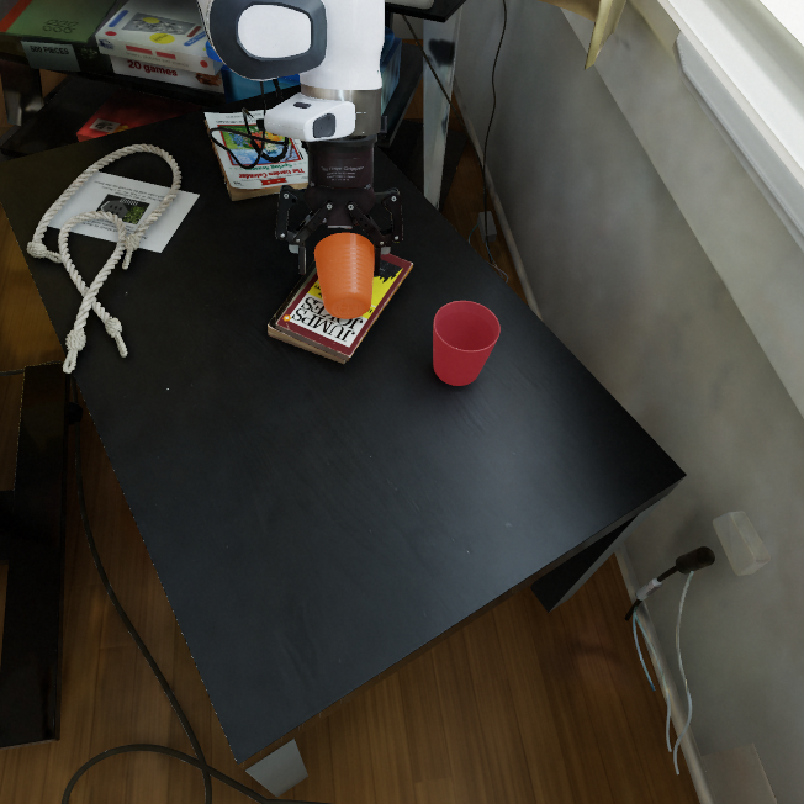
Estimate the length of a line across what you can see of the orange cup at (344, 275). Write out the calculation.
Physical size ≈ 10.3 cm
Edges: (344, 233), (344, 319)
Size in pixels = 319 - 233 = 86 px
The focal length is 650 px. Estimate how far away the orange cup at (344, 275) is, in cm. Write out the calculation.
Depth = focal length * physical size / size in pixels = 650 * 10.3 / 86 = 77.8 cm
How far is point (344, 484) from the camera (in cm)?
70.8
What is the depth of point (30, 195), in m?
0.938
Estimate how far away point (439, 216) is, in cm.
97.2
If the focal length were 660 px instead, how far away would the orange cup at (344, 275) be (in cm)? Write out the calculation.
Depth = focal length * physical size / size in pixels = 660 * 10.3 / 86 = 79.0 cm
